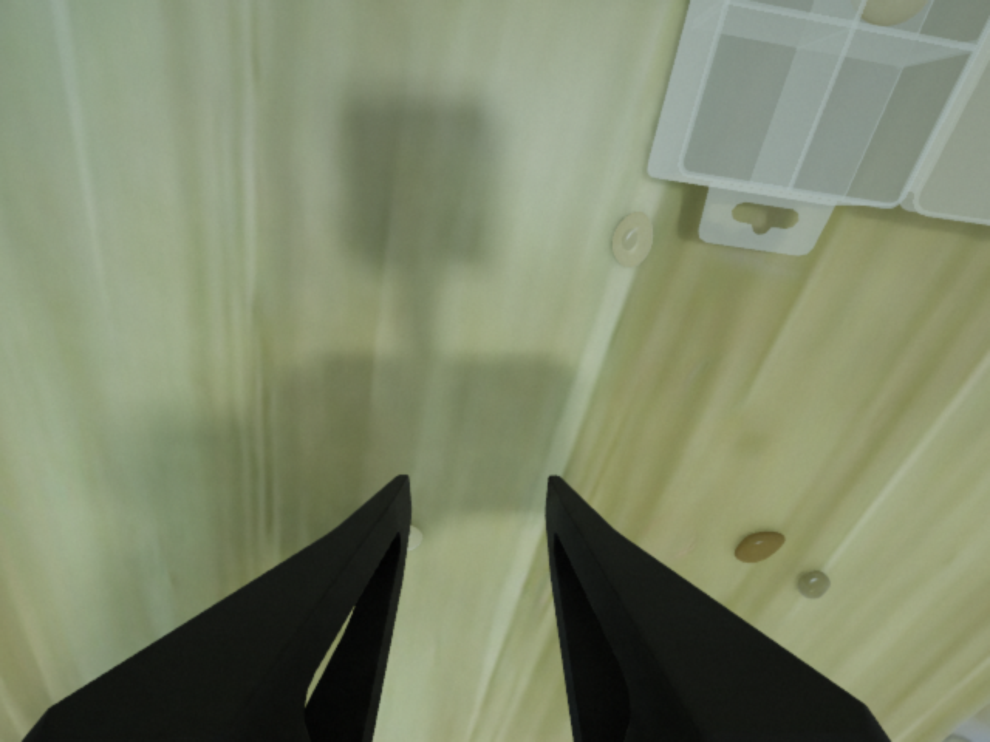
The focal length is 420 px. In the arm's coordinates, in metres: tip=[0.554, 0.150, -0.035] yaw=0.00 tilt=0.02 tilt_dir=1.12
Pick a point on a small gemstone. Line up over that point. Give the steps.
Small gemstone: pixel (638, 228)
Spot straight below the gripper: (480, 408)
Error right in the picture ≈ 0.047 m
Error up in the picture ≈ 0.066 m
Picture right, in the arm's axes = (cos(yaw), sin(yaw)) = (cos(0.00), sin(0.00)) = (1.000, 0.000)
Picture up, in the arm's axes = (-sin(yaw), cos(yaw)) = (0.000, 1.000)
Move = error right * picture right + error up * picture up = 0.047 * (1.000, 0.000) + 0.066 * (0.000, 1.000) = (0.047, 0.066) m
New position = tip + move = (0.554, 0.150) + (0.047, 0.066) = (0.601, 0.216) m
Length of the move = sqrt(0.047^2 + 0.066^2) = 0.081 m
Already lined up (within 0.02 m)? 0.081 >= 0.02, so no
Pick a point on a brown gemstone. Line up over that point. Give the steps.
Brown gemstone: pixel (752, 544)
Spot straight below the gripper: (480, 408)
Error right in the picture ≈ 0.118 m
Error up in the picture ≈ -0.064 m
Picture right, in the arm's axes = (cos(yaw), sin(yaw)) = (cos(0.00), sin(0.00)) = (1.000, 0.000)
Picture up, in the arm's axes = (-sin(yaw), cos(yaw)) = (0.000, 1.000)
Move = error right * picture right + error up * picture up = 0.118 * (1.000, 0.000) + (-0.064) * (0.000, 1.000) = (0.118, -0.064) m
New position = tip + move = (0.554, 0.150) + (0.118, -0.064) = (0.672, 0.086) m
Length of the move = sqrt(0.118^2 + (-0.064)^2) = 0.134 m
Already lined up (within 0.02 m)? 0.134 >= 0.02, so no
